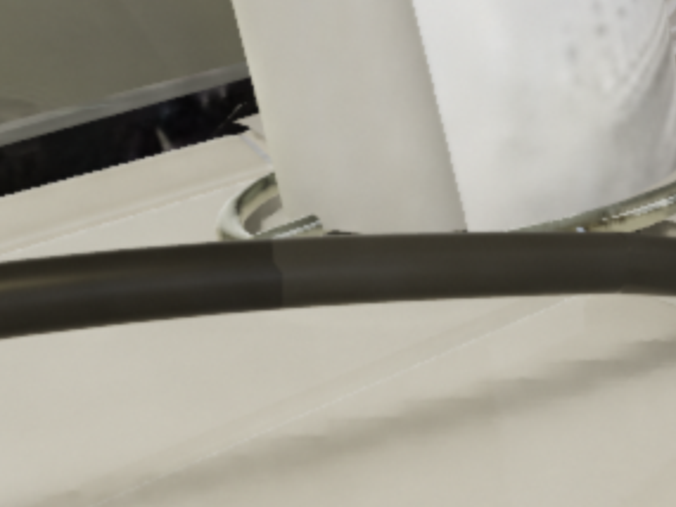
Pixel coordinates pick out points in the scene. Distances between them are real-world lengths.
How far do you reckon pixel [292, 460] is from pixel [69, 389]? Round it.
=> approx. 6 centimeters
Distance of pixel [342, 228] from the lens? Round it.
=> approx. 20 centimeters
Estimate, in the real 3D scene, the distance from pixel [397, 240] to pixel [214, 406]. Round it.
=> approx. 5 centimeters
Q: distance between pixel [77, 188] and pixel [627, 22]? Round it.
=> approx. 19 centimeters
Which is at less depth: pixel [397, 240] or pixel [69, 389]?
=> pixel [397, 240]
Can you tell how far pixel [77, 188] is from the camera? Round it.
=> approx. 31 centimeters
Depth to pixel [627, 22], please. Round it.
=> approx. 17 centimeters
